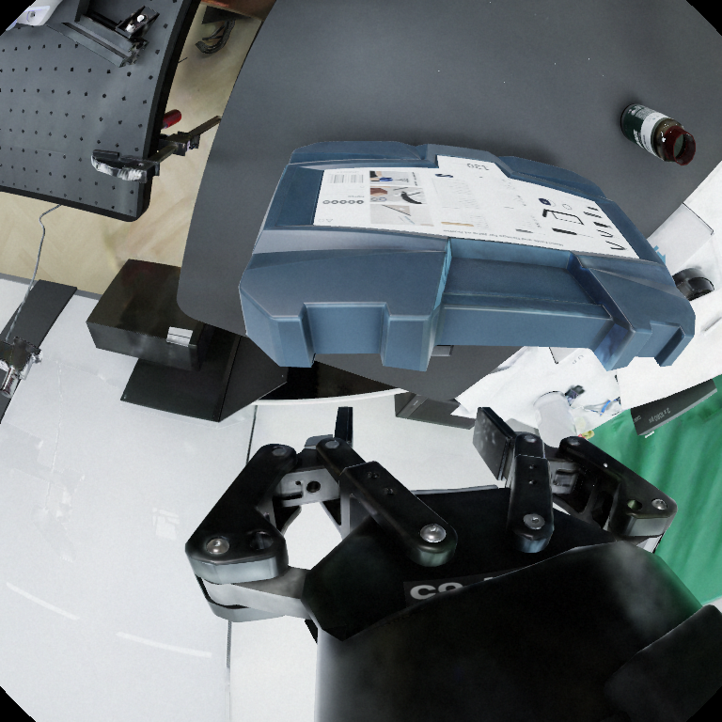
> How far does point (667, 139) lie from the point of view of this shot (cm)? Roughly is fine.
approx. 22 cm
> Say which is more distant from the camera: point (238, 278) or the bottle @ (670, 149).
point (238, 278)
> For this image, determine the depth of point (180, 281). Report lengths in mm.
approx. 538 mm
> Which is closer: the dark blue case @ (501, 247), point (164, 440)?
the dark blue case @ (501, 247)
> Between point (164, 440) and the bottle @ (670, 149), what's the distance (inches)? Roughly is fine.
approx. 64 in
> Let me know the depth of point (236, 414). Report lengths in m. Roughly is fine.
approx. 1.37 m
